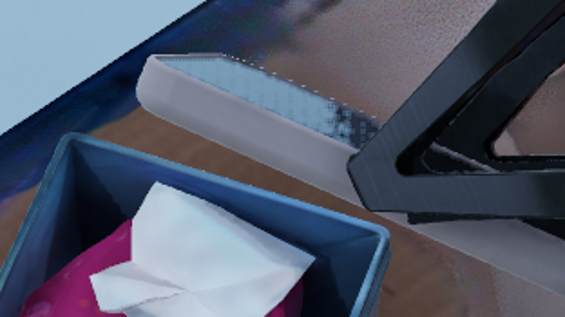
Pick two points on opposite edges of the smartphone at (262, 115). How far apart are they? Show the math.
True size ≈ 4.8 cm
Opposite edges: (145, 64), (351, 154)
Size in pixels = √((351 - 145)² + (154 - 64)²) = 225 px
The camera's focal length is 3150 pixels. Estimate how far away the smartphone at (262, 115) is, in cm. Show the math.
Depth = focal length · true size / size in pixels = 3150 · 4.8 / 225 = 67.2 cm
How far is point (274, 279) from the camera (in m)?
1.077
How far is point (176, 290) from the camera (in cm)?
106.5
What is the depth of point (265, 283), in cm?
107.6
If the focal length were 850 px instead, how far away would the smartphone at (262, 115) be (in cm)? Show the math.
Depth = focal length · true size / size in pixels = 850 · 4.8 / 225 = 18.1 cm
